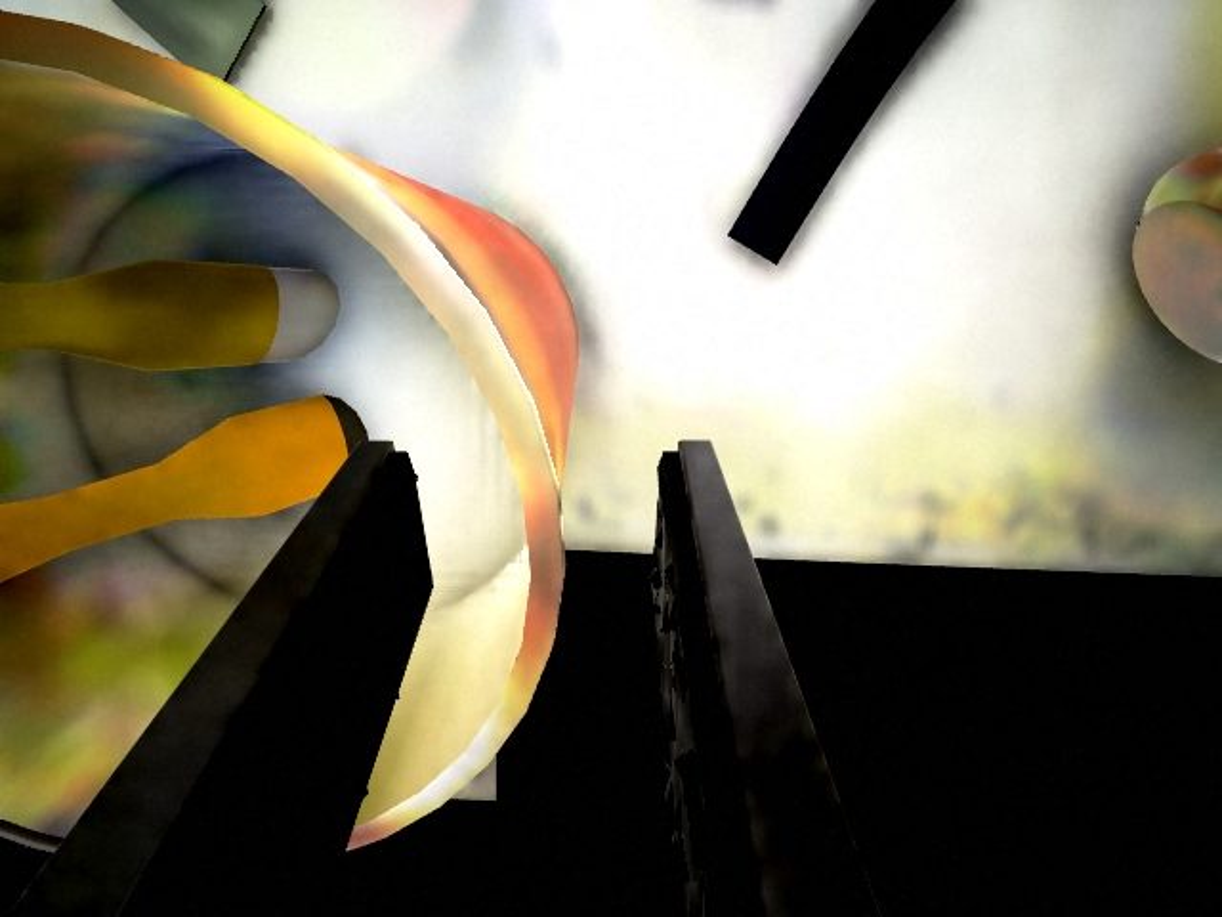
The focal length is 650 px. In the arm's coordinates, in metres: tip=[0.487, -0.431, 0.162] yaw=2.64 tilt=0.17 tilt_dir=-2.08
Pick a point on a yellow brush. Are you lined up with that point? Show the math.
Yellow brush: at (84, 319)
Spot straight below the gripper: (571, 375)
Gap right in the picture ≈ -0.066 m
Gap up in the picture ≈ 0.022 m
Picture right, in the arm's axes = (cos(yaw), sin(yaw)) = (cos(2.64), sin(2.64)) = (-0.877, 0.481)
Picture up, in the arm's axes = (-sin(yaw), cos(yaw)) = (-0.481, -0.877)
Move = gap right * picture right + gap up * picture up = -0.066 * (-0.877, 0.481) + 0.022 * (-0.481, -0.877) = (0.047, -0.051) m
Goal = tip + move = (0.487, -0.431) + (0.047, -0.051) = (0.534, -0.482) m
Distance to move = sqrt(0.047^2 + (-0.051)^2) = 0.069 m
Lined up (within 0.02 m)? 0.069 >= 0.02, so no
